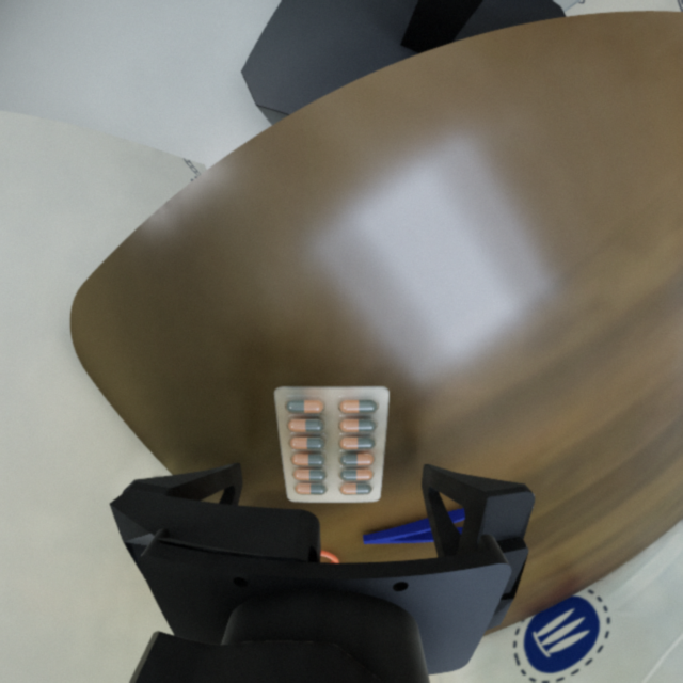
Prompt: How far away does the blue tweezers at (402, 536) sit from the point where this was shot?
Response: 200mm

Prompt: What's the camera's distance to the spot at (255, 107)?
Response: 715mm

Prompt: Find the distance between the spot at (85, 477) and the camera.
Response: 133mm

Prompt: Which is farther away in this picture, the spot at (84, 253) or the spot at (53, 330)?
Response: The spot at (84, 253)

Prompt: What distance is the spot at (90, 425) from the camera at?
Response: 153mm

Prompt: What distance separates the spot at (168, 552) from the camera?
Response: 70mm

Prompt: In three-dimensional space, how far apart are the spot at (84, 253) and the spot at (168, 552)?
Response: 235mm

